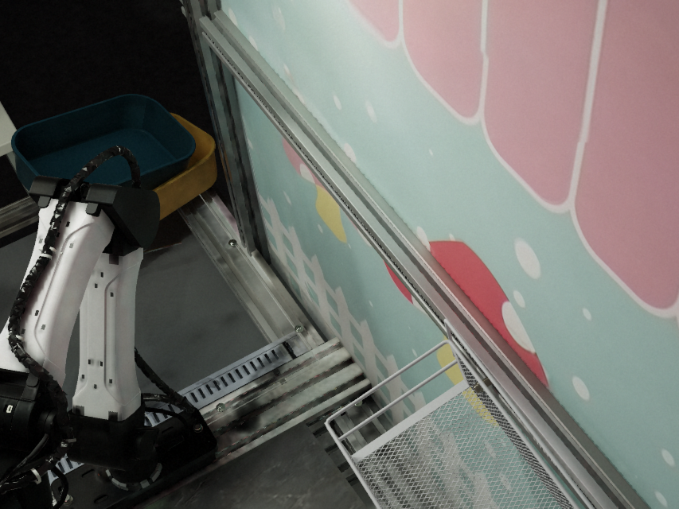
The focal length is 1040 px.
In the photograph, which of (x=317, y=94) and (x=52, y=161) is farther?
(x=52, y=161)

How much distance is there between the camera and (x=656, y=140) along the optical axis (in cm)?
58.1

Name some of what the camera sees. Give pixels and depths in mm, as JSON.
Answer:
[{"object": "white wire basket", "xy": [492, 408], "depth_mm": 895}]

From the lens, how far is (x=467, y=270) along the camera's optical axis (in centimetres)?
89.9

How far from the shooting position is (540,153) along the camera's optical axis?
703 mm

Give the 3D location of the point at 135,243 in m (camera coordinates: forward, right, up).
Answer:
(1.103, -0.215, 0.011)

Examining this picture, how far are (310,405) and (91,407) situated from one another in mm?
315

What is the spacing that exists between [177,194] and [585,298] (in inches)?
35.85

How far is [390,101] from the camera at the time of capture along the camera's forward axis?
0.890 meters

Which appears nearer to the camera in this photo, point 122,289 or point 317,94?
point 317,94

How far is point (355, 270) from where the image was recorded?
1.194 meters

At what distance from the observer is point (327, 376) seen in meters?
1.393

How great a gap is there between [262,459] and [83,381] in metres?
0.267

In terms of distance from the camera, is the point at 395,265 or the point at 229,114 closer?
the point at 395,265

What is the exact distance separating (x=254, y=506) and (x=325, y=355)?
23.9 centimetres

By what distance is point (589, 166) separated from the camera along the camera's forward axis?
25.81 inches

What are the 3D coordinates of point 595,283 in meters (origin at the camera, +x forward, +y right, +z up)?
(0.712, 0.175, -0.020)

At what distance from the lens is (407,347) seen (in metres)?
1.148
